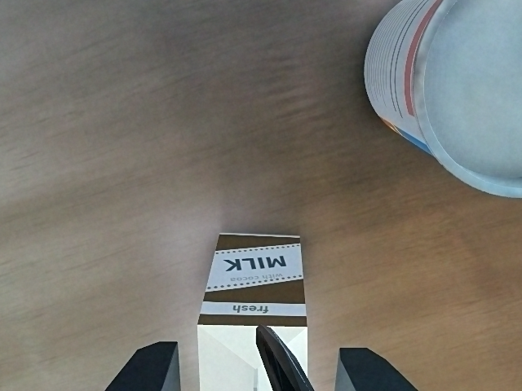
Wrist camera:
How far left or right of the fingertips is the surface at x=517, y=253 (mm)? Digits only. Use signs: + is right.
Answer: +120
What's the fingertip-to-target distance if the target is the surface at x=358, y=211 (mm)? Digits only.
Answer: 94
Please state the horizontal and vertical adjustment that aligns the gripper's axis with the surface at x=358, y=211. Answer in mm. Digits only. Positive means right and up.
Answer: (+45, +26)
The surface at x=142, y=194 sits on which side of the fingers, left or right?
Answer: left
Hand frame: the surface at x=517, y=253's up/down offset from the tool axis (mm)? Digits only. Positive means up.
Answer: +6
